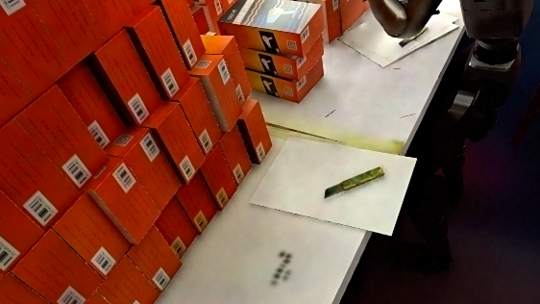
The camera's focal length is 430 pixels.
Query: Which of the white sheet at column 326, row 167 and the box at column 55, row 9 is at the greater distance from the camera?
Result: I'd go with the white sheet.
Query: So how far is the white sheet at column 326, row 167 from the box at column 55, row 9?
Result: Roughly 46.7 centimeters.
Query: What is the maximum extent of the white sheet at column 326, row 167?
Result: About 25.5 centimeters.
